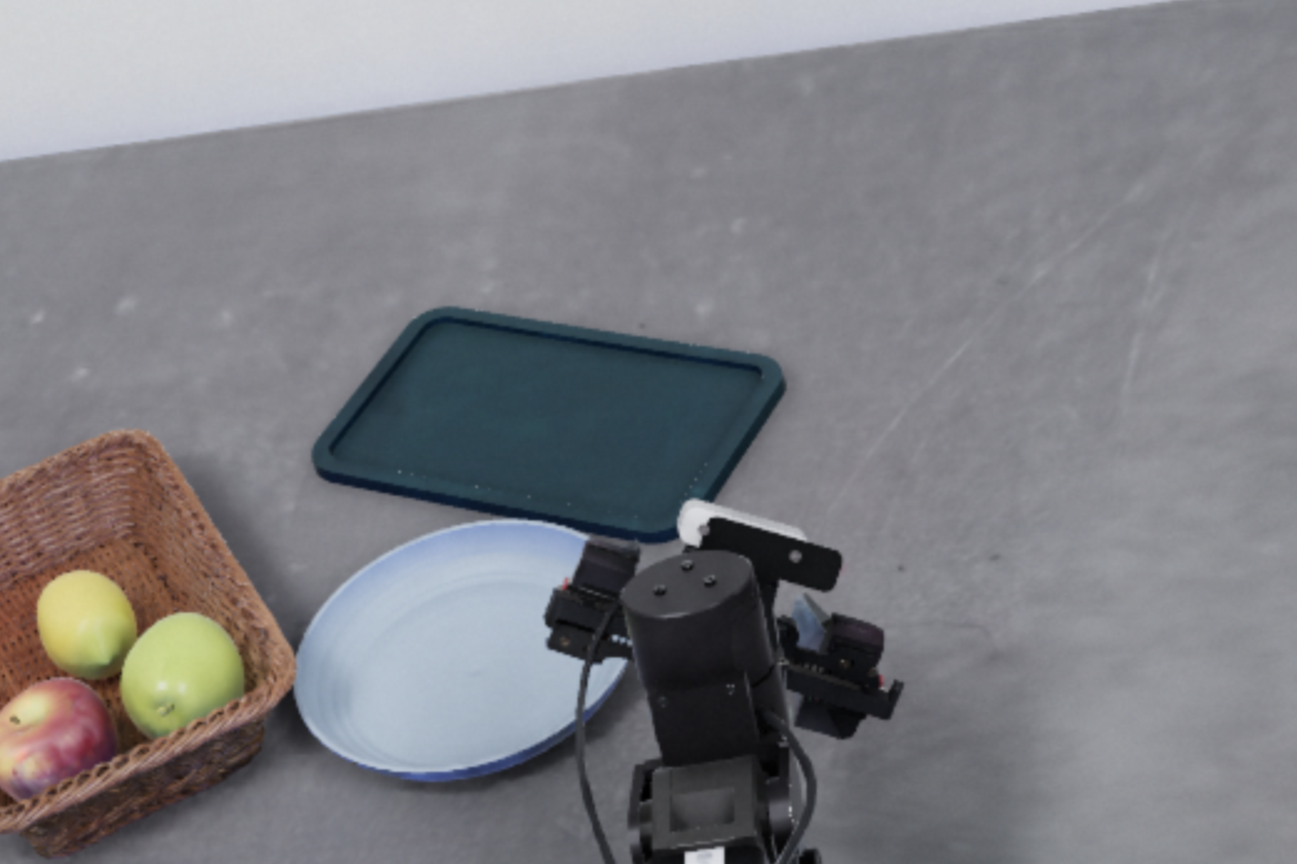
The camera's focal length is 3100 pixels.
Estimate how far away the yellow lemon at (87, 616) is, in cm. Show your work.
Actual span ~ 6.4 cm
Opposite edges: (87, 570), (87, 679)
Span in pixels = 679 - 570 = 109 px
Distance from the camera = focal length * actual span / span in pixels = 3100 * 6.4 / 109 = 182.0 cm
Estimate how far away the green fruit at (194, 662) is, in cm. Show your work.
Actual span ~ 6.9 cm
Opposite edges: (122, 700), (233, 642)
Span in pixels = sqrt((233 - 122)**2 + (700 - 642)**2) = 125 px
Distance from the camera = focal length * actual span / span in pixels = 3100 * 6.9 / 125 = 171.1 cm
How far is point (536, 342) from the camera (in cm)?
194.7
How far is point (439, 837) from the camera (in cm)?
165.1
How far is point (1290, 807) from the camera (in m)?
1.523
